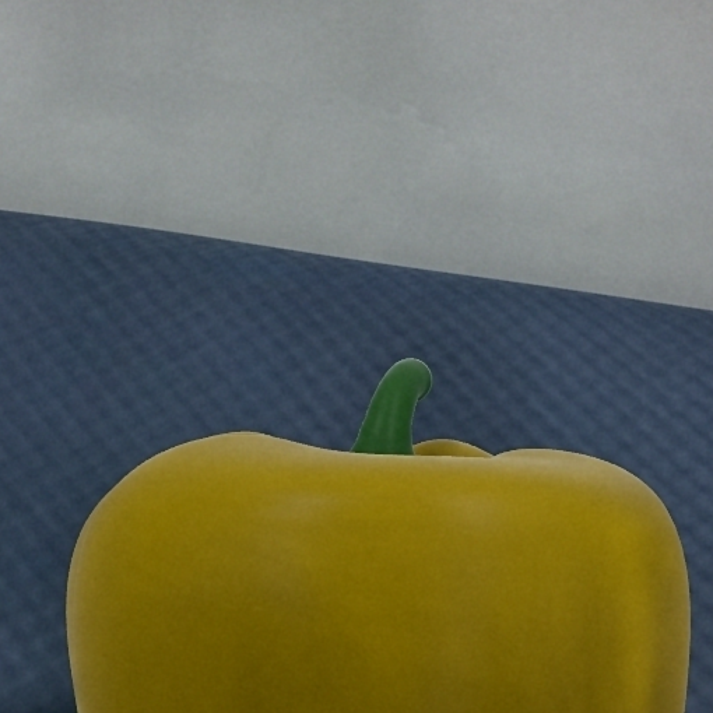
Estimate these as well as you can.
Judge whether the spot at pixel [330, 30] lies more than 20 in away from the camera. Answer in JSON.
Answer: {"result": false}
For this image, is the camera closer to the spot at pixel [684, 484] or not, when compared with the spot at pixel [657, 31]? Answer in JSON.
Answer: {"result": true}
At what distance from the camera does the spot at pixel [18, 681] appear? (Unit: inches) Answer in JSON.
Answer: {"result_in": 7.3}
